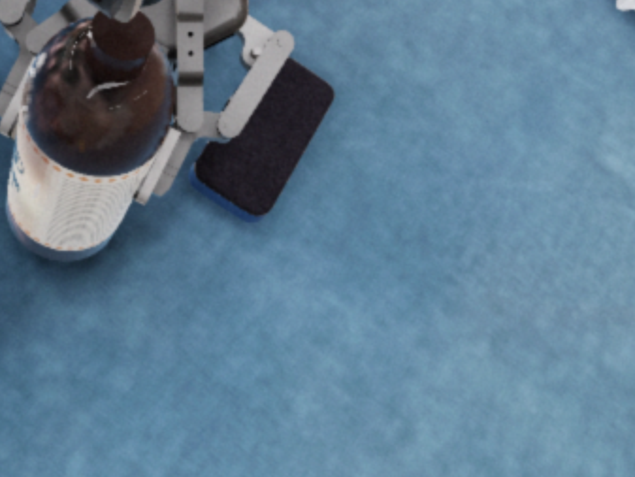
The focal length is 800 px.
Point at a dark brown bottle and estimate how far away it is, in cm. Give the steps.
Location: (113, 138)
Opposite edges: (17, 122), (161, 147)
Size in pixels = √((161 − 17)² + (147 − 122)²) = 146 px
Physical size ≈ 6.3 cm
Depth = focal length × physical size / size in pixels = 800 × 6.3 / 146 = 34.5 cm
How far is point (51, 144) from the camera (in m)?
0.325
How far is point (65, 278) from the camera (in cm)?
45.1
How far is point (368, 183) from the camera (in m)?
0.532
